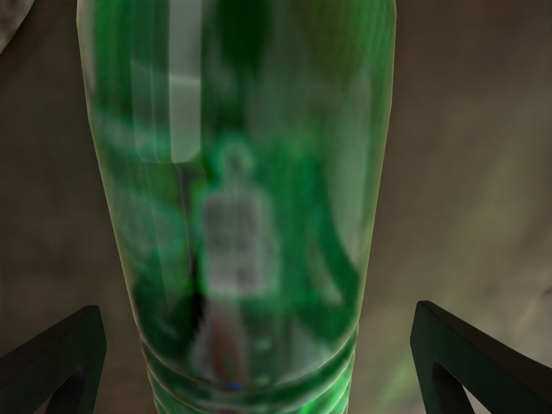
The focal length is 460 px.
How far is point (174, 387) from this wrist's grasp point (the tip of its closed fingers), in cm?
2.8

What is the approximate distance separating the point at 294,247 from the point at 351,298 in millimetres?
24

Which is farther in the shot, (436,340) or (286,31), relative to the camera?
(436,340)

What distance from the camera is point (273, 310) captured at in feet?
0.26

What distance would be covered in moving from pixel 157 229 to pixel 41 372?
0.04 metres

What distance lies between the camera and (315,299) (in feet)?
0.26

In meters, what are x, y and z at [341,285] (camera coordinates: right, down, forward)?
(0.012, 0.014, 0.084)

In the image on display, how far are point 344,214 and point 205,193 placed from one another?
0.076 feet

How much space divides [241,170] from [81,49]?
0.100 ft

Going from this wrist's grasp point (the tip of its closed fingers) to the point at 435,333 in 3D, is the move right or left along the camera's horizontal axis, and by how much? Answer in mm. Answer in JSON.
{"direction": "right", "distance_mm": 39}

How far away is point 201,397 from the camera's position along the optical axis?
3.64 inches

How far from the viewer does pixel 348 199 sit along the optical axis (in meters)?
0.07

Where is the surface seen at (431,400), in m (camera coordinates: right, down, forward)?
(0.036, 0.044, 0.105)

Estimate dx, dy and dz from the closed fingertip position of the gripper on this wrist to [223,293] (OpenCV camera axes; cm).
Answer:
(-0.4, -1.5, -4.1)

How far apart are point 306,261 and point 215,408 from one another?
41 millimetres

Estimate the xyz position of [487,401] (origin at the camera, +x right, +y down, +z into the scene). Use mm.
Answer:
(37, 34, 82)

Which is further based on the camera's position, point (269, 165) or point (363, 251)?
point (363, 251)

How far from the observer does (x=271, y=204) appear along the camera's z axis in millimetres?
66

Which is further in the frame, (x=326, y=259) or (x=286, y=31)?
(x=326, y=259)

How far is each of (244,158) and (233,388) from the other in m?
0.05

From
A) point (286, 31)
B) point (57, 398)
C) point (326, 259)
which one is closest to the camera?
point (286, 31)

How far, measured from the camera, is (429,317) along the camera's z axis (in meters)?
0.11

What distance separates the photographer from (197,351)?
0.08 metres

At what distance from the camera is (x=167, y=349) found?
8.8cm

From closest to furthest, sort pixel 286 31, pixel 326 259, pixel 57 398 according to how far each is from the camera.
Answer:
pixel 286 31
pixel 326 259
pixel 57 398

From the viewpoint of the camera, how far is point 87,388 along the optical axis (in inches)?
4.08
